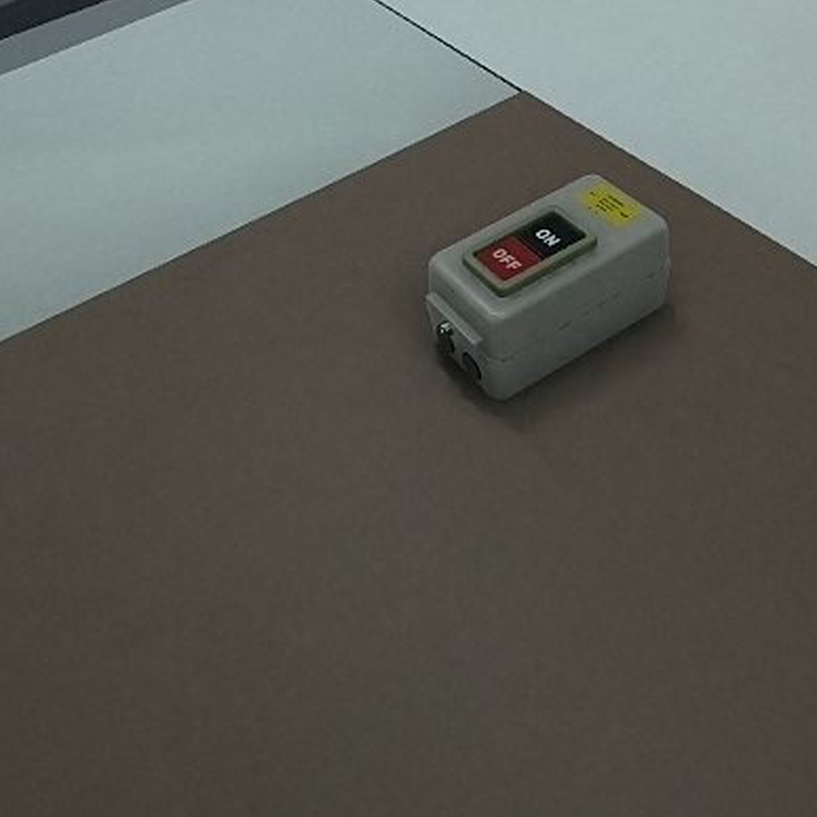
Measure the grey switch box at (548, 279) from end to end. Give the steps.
Real size ~ 11.3 cm
Endpoints: (441, 344), (656, 215)
Size in pixels = sqrt((656 - 441)**2 + (344 - 215)**2) = 251 px
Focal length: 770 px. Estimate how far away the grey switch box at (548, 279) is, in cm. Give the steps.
Distance = focal length * real size / size in pixels = 770 * 11.3 / 251 = 34.7 cm
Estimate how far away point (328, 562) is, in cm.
31.3
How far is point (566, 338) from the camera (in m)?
0.350
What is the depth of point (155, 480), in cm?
35.0
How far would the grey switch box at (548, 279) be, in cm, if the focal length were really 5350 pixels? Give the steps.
Distance = focal length * real size / size in pixels = 5350 * 11.3 / 251 = 240.9 cm
